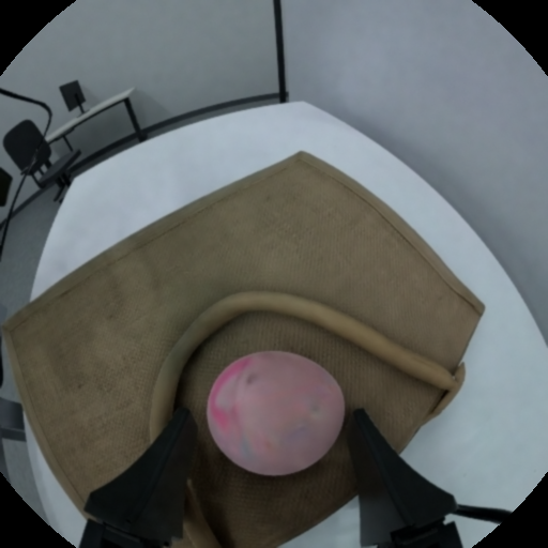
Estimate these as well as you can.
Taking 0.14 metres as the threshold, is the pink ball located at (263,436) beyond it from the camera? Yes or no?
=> no
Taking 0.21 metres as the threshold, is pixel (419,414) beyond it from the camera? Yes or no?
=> no
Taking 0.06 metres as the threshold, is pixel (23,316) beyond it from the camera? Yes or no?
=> yes
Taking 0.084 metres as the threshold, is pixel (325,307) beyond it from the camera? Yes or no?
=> yes
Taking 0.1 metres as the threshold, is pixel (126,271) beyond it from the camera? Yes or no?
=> yes
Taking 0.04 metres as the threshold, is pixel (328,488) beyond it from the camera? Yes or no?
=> yes
